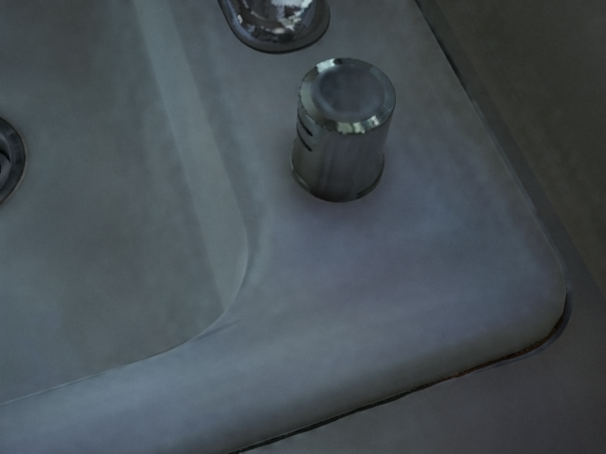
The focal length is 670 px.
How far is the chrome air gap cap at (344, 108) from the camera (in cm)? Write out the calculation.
Real span ≈ 6.7 cm
Endpoints: (330, 202), (353, 58)
Span in pixels = √((353 - 330)² + (202 - 58)²) = 146 px
Distance from the camera = focal length × real span / span in pixels = 670 × 6.7 / 146 = 30.7 cm
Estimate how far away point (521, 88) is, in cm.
36.1
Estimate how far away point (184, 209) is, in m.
0.499
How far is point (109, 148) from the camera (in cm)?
55.5
